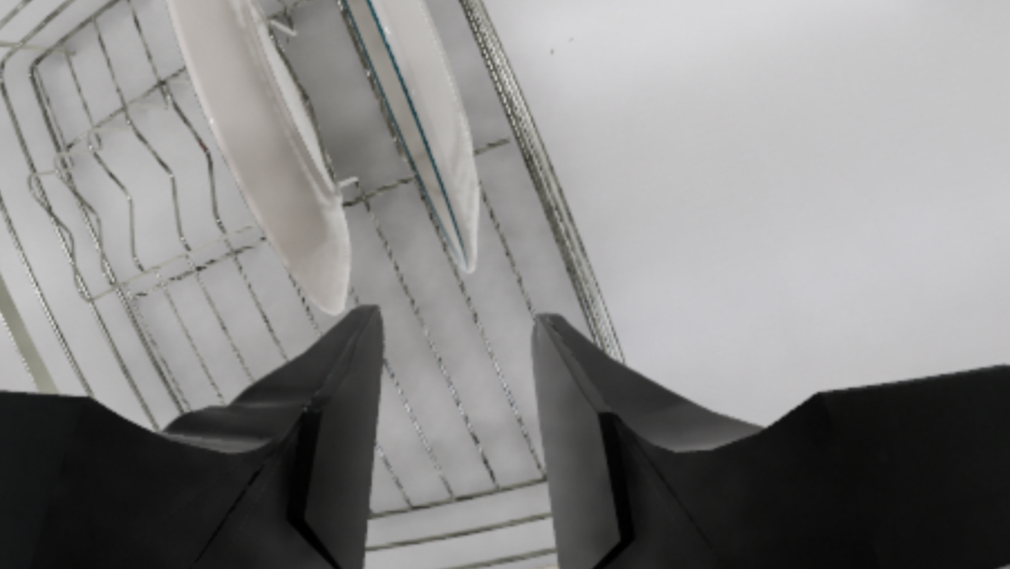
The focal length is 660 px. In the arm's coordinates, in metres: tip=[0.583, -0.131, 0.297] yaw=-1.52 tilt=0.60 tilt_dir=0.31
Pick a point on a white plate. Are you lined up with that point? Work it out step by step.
White plate: at (428, 88)
Where the gripper would land, going straight down: (532, 161)
Gap right in the image ≈ -0.015 m
Gap up in the image ≈ 0.046 m
Image right, in the arm's axes = (cos(yaw), sin(yaw)) = (cos(-1.52), sin(-1.52)) = (0.051, -0.999)
Image up, in the arm's axes = (-sin(yaw), cos(yaw)) = (0.999, 0.051)
Move = gap right × image right + gap up × image up = -0.015 × (0.051, -0.999) + 0.046 × (0.999, 0.051) = (0.045, 0.017) m
Target = tip + move = (0.583, -0.131) + (0.045, 0.017) = (0.628, -0.114) m
Length of the move = √(0.045² + 0.017²) = 0.048 m
Lined up (within 0.02 m)? 0.048 ≥ 0.02, so no
